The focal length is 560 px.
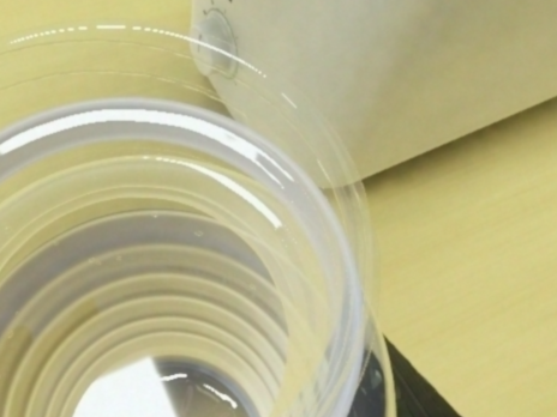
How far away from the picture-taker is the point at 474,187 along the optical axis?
310 mm

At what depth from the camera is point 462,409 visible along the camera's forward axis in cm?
25.2

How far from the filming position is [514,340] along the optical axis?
271 millimetres

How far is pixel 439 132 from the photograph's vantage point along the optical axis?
28.8 cm

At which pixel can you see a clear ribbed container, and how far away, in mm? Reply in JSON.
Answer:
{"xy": [76, 171], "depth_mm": 58}

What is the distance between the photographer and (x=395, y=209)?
297mm

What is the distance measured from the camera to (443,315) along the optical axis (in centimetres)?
27.2

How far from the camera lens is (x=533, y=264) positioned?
0.293 meters

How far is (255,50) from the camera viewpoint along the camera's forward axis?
0.807ft
